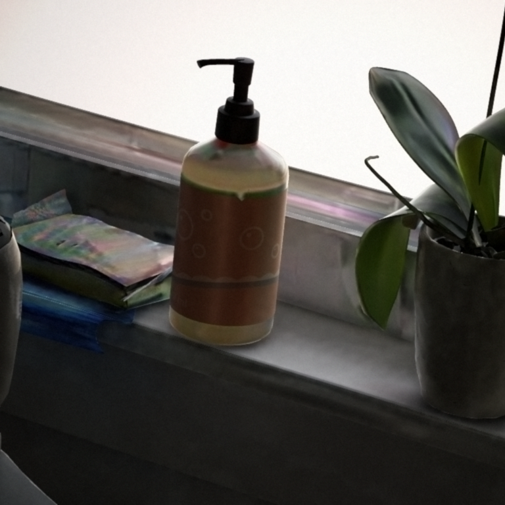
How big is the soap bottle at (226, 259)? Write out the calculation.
Physical size ≈ 12.8 cm
Edge pixels: (219, 345), (237, 144)
Size in the image = sqrt((237 - 219)^2 + (345 - 144)^2) = 202 px
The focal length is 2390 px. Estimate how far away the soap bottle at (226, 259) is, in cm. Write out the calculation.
Depth = focal length * physical size / size in the image = 2390 * 12.8 / 202 = 151.4 cm
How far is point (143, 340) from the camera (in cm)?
152.5
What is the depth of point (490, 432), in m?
1.426
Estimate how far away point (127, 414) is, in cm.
156.2
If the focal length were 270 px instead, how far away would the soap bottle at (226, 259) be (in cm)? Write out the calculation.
Depth = focal length * physical size / size in the image = 270 * 12.8 / 202 = 17.1 cm
